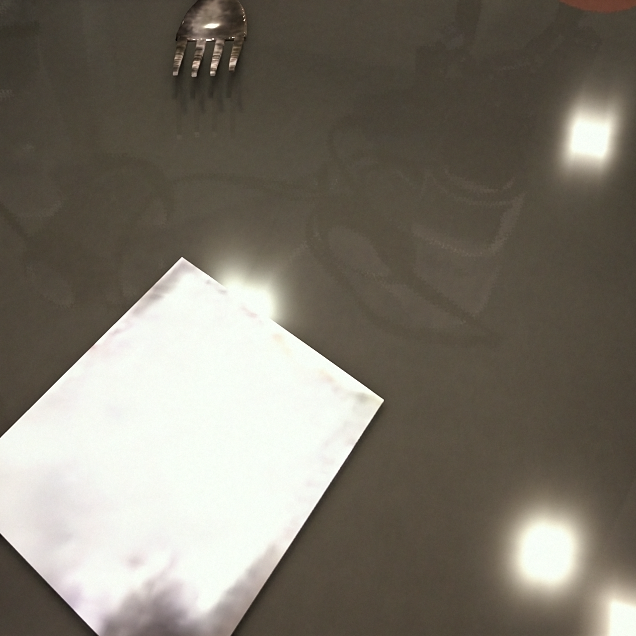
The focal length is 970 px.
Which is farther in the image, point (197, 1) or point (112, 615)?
point (197, 1)

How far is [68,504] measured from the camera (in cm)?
19.9

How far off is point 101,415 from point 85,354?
0.065 feet

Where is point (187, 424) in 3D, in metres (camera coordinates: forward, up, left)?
(0.216, -0.024, 0.029)

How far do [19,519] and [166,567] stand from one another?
32 millimetres

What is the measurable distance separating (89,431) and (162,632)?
2.04 inches

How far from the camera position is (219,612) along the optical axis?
18.4 cm

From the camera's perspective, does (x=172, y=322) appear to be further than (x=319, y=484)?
Yes

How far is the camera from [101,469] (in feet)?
0.676

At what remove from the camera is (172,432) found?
0.214 meters

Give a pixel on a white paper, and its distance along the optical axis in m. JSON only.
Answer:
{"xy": [121, 445], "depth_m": 0.211}

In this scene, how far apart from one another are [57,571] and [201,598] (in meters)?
0.029

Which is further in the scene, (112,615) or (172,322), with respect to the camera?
(172,322)

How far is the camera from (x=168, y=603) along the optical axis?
0.605ft

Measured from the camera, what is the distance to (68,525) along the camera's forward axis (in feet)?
0.641

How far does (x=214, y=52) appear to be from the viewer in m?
0.334

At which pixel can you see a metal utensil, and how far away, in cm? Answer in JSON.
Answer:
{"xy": [214, 22], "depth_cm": 35.0}

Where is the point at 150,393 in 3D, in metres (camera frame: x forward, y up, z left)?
(0.222, -0.017, 0.039)

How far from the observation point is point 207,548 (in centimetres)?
19.3
